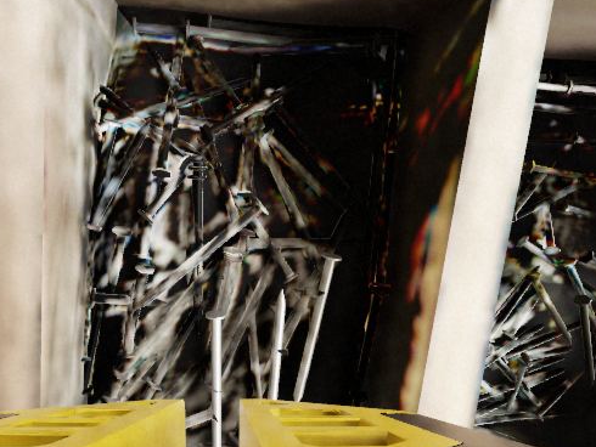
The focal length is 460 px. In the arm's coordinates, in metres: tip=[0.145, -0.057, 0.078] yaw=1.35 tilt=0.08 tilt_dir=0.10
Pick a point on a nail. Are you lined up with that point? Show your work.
Nail: at (151, 296)
Spot straight below the gripper: (215, 376)
Offset right in the image ≈ -0.016 m
Offset up in the image ≈ 0.022 m
Image right, in the arm's axes = (cos(yaw), sin(yaw)) = (cos(1.35), sin(1.35)) = (0.219, 0.976)
Image up, in the arm's axes = (-sin(yaw), cos(yaw)) = (-0.976, 0.219)
Move = offset right · image right + offset up · image up = -0.016 · (0.219, 0.976) + 0.022 · (-0.976, 0.219) = (-0.025, -0.011) m
New position = tip + move = (0.145, -0.057) + (-0.025, -0.011) = (0.120, -0.068) m
Distance to move = √((-0.025)² + (-0.011)²) = 0.027 m
Lined up (within 0.02 m)? 0.027 ≥ 0.02, so no
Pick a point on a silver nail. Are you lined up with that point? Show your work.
Silver nail: at (303, 371)
Spot straight below the gripper: (215, 376)
Offset right in the image ≈ 0.022 m
Offset up in the image ≈ 0.002 m
Image right, in the arm's axes = (cos(yaw), sin(yaw)) = (cos(1.35), sin(1.35)) = (0.219, 0.976)
Image up, in the arm's axes = (-sin(yaw), cos(yaw)) = (-0.976, 0.219)
Move = offset right · image right + offset up · image up = 0.022 · (0.219, 0.976) + 0.002 · (-0.976, 0.219) = (0.003, 0.022) m
New position = tip + move = (0.145, -0.057) + (0.003, 0.022) = (0.148, -0.035) m
Distance to move = √(0.003² + 0.022²) = 0.022 m
Lined up (within 0.02 m)? 0.022 ≥ 0.02, so no
